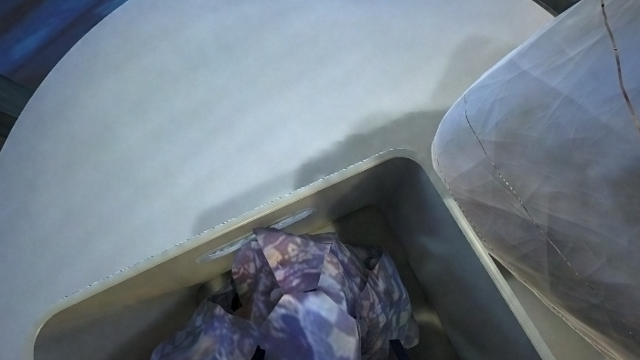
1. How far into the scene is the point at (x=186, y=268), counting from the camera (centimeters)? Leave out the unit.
20.3
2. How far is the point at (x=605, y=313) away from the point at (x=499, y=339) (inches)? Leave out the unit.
3.4
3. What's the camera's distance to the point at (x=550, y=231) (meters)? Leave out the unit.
0.165
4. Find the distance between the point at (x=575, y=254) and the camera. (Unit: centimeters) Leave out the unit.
15.7
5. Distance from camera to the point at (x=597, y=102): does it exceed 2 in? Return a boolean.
true
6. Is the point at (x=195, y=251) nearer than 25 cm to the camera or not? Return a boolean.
true
